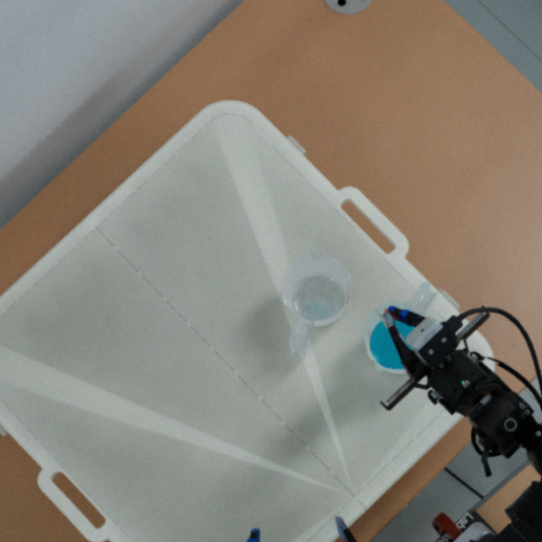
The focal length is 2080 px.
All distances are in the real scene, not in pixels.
From the spot at (281, 186) to the spot at (234, 59) it is 0.3 m.
The spot at (352, 11) sits 3.1 m from the camera.
Along the camera's viewing axis, the spot at (103, 423) is 2.8 m out.
From the viewpoint of this photo, the spot at (234, 59) is 3.1 m away.
